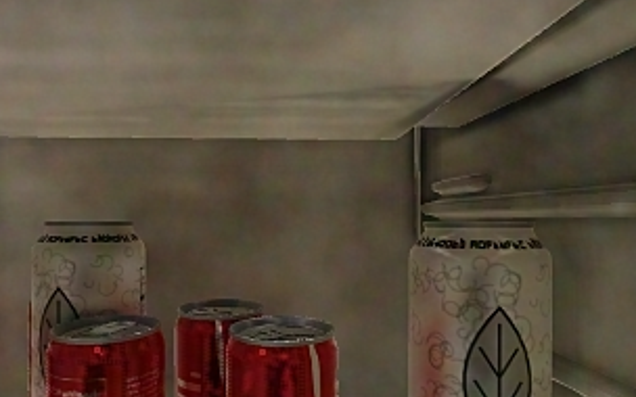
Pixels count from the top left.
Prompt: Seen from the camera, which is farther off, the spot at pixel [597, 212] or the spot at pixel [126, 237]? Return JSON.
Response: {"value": "spot at pixel [126, 237]"}

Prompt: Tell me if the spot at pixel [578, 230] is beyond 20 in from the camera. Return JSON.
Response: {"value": false}

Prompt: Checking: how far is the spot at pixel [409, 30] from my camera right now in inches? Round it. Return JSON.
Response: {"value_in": 7}

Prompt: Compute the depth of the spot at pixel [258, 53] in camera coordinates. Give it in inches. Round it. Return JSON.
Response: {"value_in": 7}

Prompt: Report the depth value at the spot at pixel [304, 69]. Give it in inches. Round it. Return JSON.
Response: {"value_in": 8}

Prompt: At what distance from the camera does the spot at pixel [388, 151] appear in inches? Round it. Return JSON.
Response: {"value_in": 16}

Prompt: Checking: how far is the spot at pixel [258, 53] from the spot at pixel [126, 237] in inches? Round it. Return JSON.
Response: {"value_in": 6}

